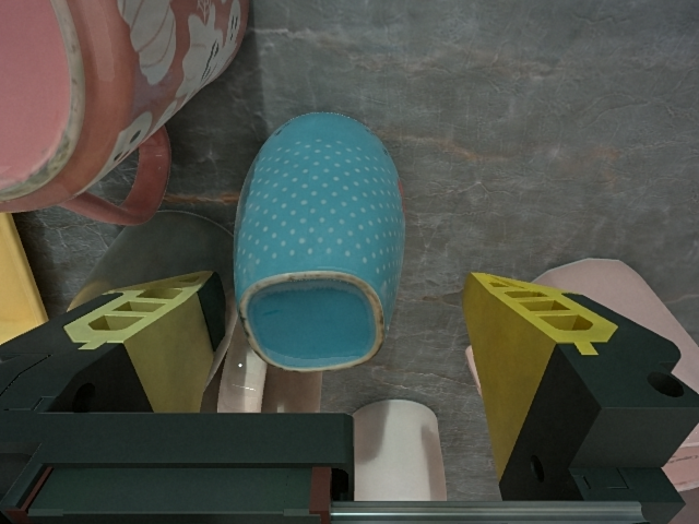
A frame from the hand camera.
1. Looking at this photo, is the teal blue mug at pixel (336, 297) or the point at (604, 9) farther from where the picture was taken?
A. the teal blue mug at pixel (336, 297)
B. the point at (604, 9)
B
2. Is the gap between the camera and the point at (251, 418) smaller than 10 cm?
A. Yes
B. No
A
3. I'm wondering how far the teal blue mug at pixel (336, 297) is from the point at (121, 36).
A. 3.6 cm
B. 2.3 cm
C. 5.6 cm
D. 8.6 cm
D
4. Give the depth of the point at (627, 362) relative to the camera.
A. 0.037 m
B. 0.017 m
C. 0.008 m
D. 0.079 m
D
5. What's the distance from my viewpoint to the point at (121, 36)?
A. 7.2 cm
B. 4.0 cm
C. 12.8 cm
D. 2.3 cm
A
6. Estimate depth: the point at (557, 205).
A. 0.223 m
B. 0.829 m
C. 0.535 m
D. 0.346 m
A
